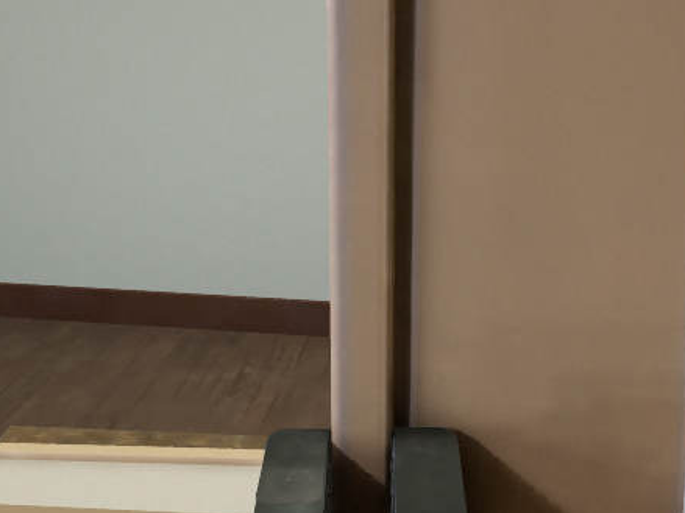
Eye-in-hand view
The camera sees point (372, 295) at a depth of 11.4 centimetres.
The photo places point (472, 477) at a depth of 12.2 centimetres.
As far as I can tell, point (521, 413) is 12.0 centimetres from the camera.
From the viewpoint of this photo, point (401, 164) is 11.4 centimetres away.
